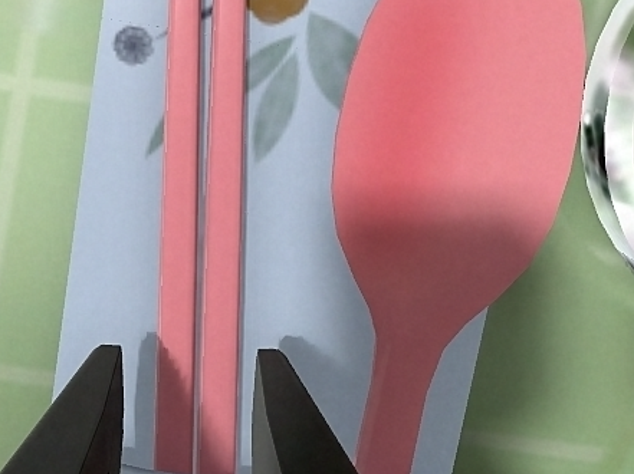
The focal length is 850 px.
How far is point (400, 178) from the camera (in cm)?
12.0
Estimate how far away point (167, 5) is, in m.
0.119
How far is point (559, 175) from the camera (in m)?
0.117
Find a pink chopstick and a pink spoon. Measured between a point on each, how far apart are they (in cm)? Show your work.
Pink chopstick: at (224, 46), depth ≈ 11.6 cm
Pink spoon: at (463, 29), depth ≈ 11.6 cm
Offset across the image ≈ 3.3 cm
Depth offset = 11.6 - 11.6 = 0.0 cm
Total distance = √(offset across the image² + depth offset²) = √(3.3² + 0.0²) = 3.3 cm
